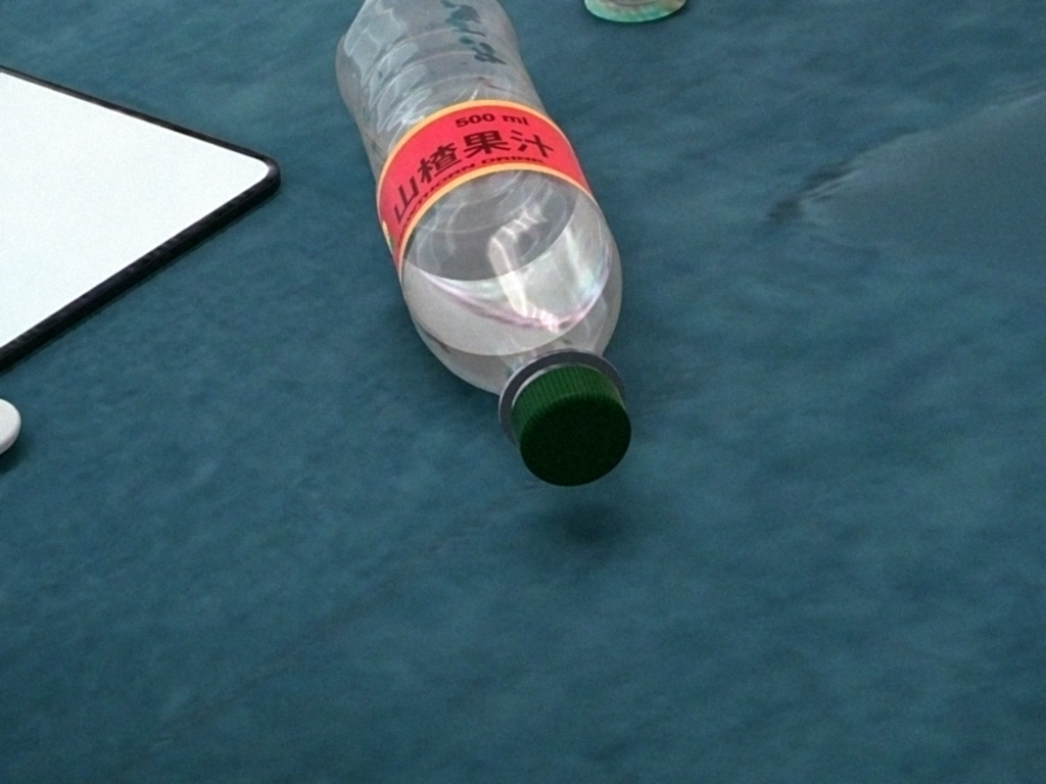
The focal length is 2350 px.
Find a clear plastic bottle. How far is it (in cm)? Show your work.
Location: (486, 217)
Endpoints: (388, 244), (581, 168)
Span in the image = sqrt((581 - 388)**2 + (244 - 168)**2) = 207 px
Actual span ~ 6.0 cm
Distance from the camera = focal length * actual span / span in the image = 2350 * 6.0 / 207 = 68.1 cm
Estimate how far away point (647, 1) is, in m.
0.866
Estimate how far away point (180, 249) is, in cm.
75.1
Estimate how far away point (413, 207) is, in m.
0.670
